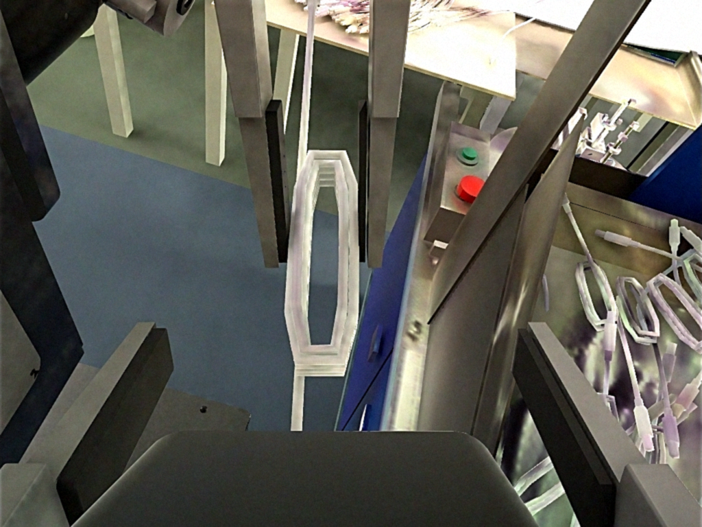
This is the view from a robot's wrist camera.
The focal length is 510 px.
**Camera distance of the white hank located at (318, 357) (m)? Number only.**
0.132

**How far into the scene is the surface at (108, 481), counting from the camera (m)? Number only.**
0.092

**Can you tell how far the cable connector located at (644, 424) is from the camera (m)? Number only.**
0.292

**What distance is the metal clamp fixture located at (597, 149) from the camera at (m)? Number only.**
0.707

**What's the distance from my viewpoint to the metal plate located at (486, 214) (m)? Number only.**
0.495

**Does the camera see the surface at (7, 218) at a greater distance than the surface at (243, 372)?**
no

